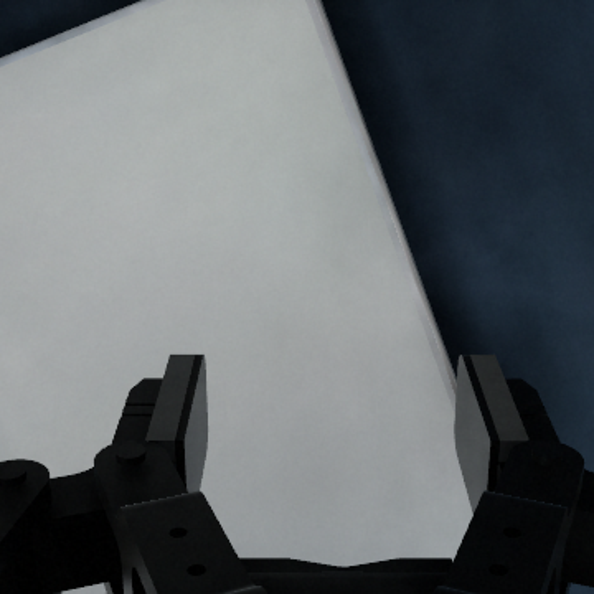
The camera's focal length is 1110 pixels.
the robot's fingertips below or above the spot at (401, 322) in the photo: below
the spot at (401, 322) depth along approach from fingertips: 39 mm
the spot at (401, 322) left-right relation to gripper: right
